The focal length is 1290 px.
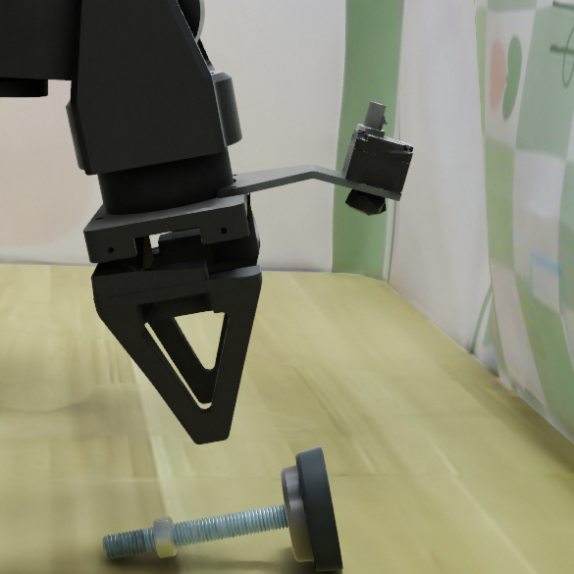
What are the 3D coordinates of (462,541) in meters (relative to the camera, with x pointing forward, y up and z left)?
(0.662, -0.132, -0.091)

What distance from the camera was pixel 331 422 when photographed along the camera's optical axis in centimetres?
83.7

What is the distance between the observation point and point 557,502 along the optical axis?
724 millimetres

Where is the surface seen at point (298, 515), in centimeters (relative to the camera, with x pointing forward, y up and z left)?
(59.2, -10.6, -0.5)

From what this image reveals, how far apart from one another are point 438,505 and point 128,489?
0.17 m

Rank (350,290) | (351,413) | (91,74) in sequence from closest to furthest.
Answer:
(91,74) < (351,413) < (350,290)

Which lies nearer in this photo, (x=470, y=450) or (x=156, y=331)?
(x=156, y=331)

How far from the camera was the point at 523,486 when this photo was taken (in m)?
0.75

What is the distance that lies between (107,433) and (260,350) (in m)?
0.23

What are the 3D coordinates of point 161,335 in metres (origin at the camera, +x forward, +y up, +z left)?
(0.598, -0.022, 0.058)

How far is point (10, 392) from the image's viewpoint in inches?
33.49

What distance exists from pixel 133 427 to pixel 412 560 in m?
0.23

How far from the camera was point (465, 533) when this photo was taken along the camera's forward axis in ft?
2.21

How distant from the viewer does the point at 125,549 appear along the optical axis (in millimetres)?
609

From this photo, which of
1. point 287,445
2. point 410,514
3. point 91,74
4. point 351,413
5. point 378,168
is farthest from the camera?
point 351,413

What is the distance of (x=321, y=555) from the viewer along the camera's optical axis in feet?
1.94

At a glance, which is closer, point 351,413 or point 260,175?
point 260,175

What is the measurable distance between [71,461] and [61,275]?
1.609 ft

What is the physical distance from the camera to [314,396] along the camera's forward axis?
0.89 metres

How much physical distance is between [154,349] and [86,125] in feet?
0.31

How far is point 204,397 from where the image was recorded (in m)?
0.60

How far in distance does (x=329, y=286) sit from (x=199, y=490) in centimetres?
55.5

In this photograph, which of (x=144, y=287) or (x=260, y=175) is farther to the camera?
(x=260, y=175)
